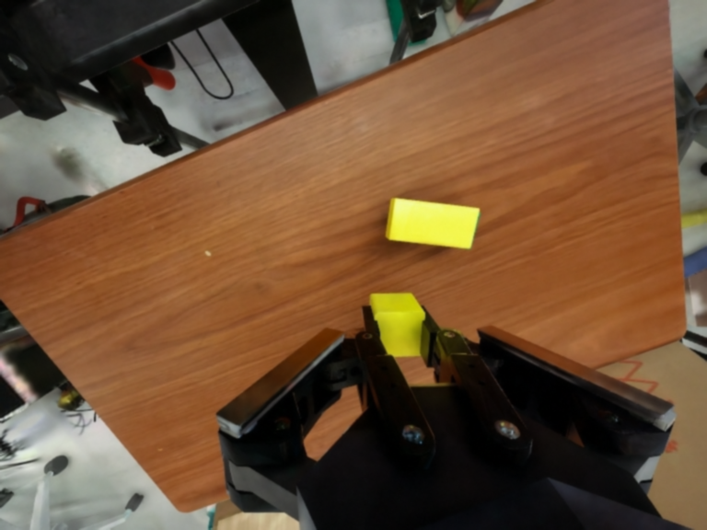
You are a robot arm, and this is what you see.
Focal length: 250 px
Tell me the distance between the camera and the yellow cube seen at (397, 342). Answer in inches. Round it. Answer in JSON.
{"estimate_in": 6}
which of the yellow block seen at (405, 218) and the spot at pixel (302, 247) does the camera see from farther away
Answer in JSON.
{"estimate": "spot at pixel (302, 247)"}
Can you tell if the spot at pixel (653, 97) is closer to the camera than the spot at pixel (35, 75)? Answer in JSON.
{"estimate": false}
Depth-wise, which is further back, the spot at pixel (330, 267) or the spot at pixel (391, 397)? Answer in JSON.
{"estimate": "spot at pixel (330, 267)"}
